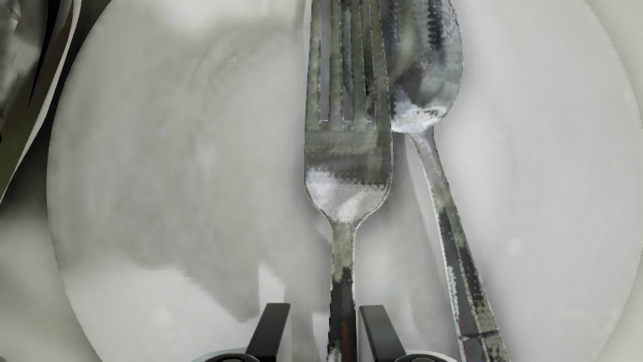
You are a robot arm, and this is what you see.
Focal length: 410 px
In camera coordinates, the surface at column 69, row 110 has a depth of 12 centimetres.
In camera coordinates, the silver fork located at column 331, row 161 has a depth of 12 centimetres.
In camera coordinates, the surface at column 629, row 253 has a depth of 12 centimetres.
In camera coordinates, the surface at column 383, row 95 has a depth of 12 centimetres.
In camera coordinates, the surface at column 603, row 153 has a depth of 12 centimetres.
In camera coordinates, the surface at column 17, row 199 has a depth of 14 centimetres.
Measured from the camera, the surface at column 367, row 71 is 13 centimetres away.
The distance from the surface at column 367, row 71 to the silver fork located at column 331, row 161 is 3 centimetres.
